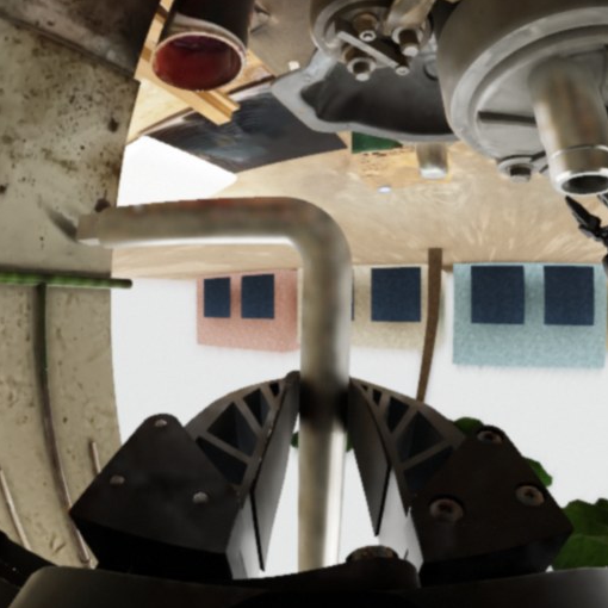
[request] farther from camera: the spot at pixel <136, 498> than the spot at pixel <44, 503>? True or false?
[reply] false
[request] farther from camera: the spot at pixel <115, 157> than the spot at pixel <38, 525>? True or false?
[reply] true
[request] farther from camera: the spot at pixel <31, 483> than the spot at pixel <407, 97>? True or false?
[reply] false
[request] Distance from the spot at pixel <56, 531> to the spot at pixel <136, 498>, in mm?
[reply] 324
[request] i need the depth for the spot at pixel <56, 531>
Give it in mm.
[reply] 203
